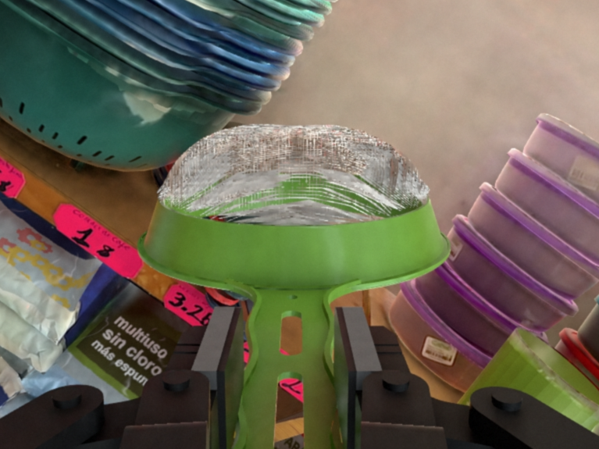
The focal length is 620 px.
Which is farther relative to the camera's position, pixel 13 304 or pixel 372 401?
pixel 13 304

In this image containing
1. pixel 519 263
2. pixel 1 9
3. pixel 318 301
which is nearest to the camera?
pixel 318 301

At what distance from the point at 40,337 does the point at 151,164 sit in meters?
0.149

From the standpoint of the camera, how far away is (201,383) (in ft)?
0.379

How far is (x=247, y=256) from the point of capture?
0.792ft

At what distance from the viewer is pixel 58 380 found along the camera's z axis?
0.440 meters

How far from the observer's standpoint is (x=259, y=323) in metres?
0.205

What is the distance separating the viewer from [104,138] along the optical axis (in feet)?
1.270

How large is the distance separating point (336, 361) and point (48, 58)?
10.92 inches

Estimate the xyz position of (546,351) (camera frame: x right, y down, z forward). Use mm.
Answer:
(175, 90, 451)

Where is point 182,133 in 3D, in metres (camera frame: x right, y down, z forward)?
(-0.078, -0.061, 0.410)

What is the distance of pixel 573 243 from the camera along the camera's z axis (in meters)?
0.502

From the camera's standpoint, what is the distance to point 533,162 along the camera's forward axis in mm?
512

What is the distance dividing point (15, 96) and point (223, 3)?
0.138m

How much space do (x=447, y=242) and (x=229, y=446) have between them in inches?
7.53

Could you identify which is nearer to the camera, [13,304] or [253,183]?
[253,183]

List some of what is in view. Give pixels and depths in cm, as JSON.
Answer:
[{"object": "purple food tub", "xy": [522, 240], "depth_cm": 50.8}, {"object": "green strainer", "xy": [190, 251], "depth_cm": 25.2}]

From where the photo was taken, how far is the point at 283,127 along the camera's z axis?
281 mm
